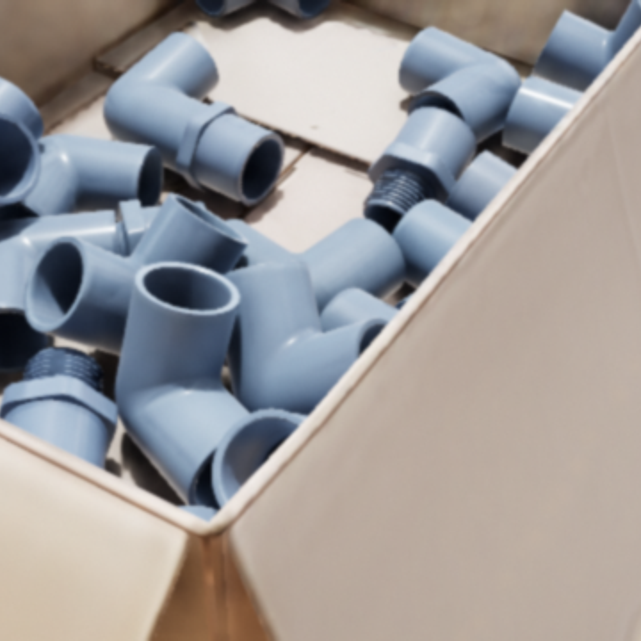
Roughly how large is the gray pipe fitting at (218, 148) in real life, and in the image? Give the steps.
Real size: about 3.7 cm
Endpoints: (183, 131), (277, 178)
Size in pixels = sqrt((277 - 183)^2 + (178 - 131)^2) = 105 px
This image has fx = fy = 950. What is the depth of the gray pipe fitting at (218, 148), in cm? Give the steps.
Distance from the camera = focal length * real size / size in pixels = 950 * 3.7 / 105 = 33.5 cm
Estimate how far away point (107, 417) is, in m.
0.233
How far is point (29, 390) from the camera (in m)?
0.228
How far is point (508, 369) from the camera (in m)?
0.181
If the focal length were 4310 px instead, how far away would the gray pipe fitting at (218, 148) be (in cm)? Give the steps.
Distance from the camera = focal length * real size / size in pixels = 4310 * 3.7 / 105 = 151.9 cm
